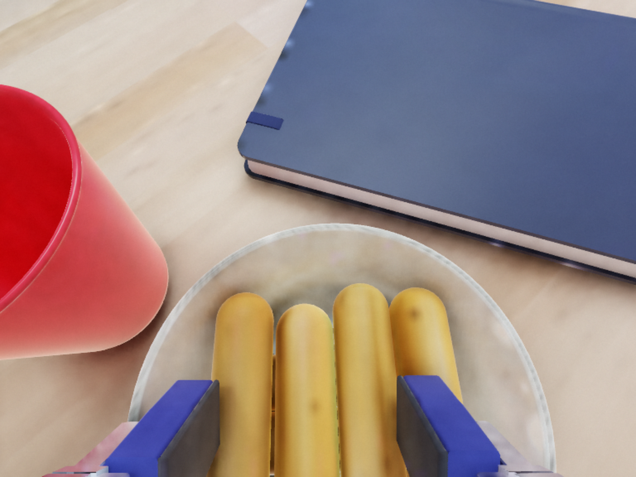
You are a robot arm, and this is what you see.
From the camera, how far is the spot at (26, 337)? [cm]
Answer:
9.1 centimetres.
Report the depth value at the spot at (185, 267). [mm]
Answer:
165 millimetres.
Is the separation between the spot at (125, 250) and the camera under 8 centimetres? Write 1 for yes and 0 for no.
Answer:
0
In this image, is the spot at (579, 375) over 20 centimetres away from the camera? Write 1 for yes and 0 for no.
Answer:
0
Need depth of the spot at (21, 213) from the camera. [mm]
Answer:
138 millimetres.
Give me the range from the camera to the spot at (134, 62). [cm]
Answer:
21.5 centimetres.
